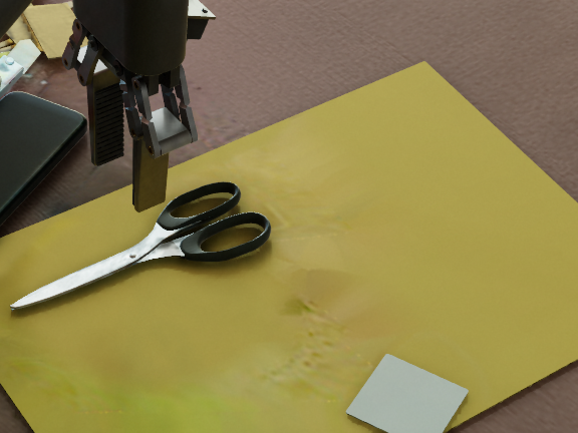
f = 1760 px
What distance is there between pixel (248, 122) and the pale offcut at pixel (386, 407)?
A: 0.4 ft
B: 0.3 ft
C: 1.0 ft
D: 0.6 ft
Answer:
C: 1.0 ft
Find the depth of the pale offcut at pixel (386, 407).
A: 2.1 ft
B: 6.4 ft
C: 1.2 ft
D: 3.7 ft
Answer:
D: 3.7 ft
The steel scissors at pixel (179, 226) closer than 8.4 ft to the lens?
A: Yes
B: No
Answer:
A: Yes
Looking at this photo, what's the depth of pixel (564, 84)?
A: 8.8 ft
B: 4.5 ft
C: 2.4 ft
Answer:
B: 4.5 ft
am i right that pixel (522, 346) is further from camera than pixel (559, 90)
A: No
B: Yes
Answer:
A: No
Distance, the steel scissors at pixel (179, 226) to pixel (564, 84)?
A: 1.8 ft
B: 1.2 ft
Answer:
B: 1.2 ft
